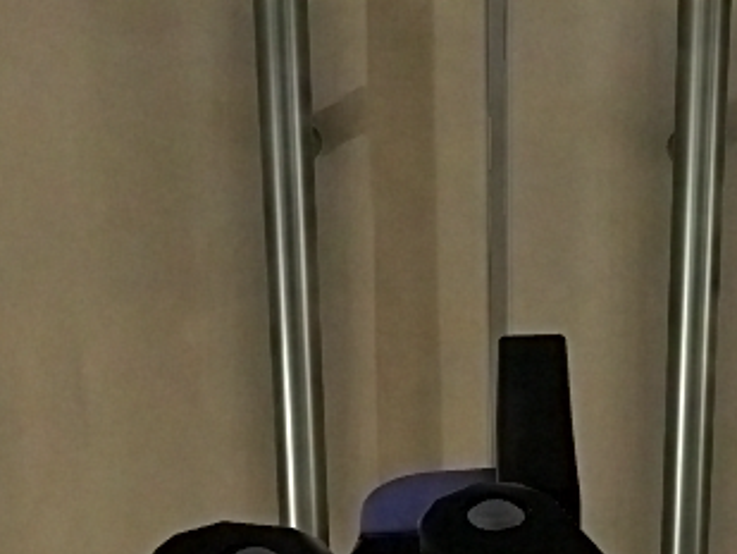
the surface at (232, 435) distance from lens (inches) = 15.4
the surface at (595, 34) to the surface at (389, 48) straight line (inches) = 1.9
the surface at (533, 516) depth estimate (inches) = 4.7
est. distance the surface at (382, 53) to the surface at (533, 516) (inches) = 10.1
